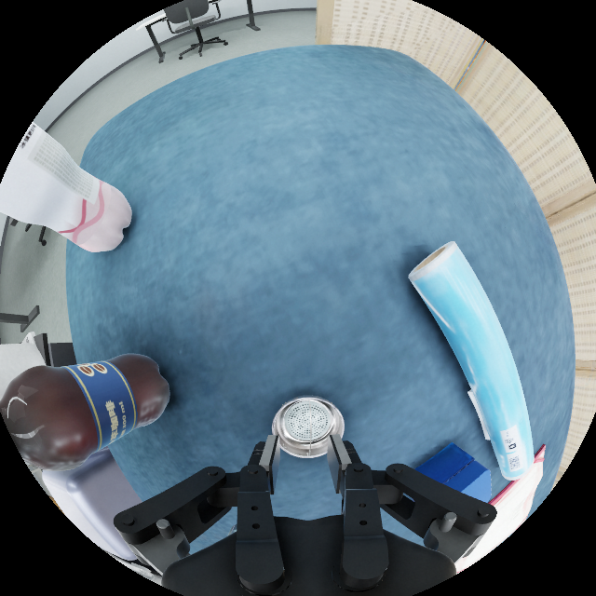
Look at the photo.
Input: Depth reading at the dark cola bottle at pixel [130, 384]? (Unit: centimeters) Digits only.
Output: 10.7
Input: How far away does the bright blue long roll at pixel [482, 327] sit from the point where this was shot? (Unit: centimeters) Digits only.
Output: 11.3
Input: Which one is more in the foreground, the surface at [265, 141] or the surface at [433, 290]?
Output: surface at [433, 290]
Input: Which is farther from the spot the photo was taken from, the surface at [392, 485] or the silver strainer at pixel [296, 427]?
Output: silver strainer at pixel [296, 427]
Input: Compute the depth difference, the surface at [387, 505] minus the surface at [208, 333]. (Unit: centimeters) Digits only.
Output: -9.5
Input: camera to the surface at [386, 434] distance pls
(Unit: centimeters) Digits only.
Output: 14.9
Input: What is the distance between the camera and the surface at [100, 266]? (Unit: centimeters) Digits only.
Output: 16.7
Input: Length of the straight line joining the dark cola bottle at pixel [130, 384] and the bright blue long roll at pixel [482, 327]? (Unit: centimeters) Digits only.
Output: 24.0
